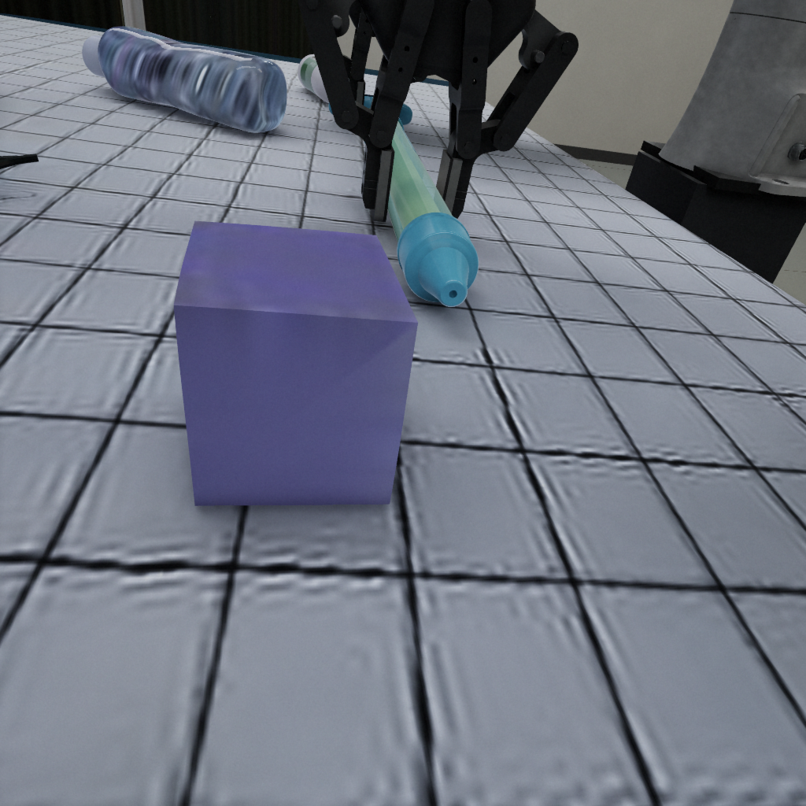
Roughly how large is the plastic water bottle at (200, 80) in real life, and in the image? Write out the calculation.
Real size ≈ 16.0 cm
Endpoints: (97, 55), (286, 102)
Size in the image = sqrt((286 - 97)^2 + (102 - 55)^2) = 195 px
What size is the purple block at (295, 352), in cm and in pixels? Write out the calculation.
Real size ≈ 7.1 cm
Endpoints: (295, 228), (295, 505)
Size in the image = 505 - 228 = 277 px
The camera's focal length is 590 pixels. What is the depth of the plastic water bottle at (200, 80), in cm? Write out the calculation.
Depth = focal length * real size / size in the image = 590 * 16.0 / 195 = 48.4 cm
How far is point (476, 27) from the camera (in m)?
0.27
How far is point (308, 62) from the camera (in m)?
0.66
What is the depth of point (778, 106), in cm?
56.9
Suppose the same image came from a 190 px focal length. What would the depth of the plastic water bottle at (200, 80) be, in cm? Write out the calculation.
Depth = focal length * real size / size in the image = 190 * 16.0 / 195 = 15.6 cm
